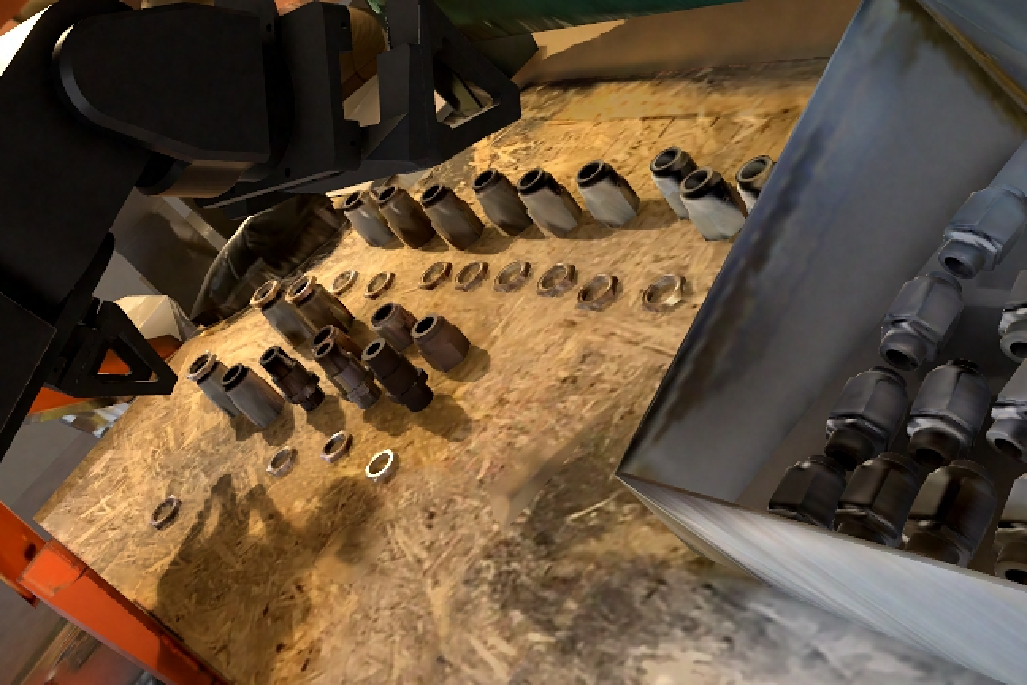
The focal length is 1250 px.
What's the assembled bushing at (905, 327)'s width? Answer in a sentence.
It measures about 2.8cm.
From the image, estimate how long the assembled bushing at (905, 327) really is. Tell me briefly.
close to 4.7cm
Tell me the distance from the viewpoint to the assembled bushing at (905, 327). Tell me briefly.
Roughly 53.2cm from the viewpoint.
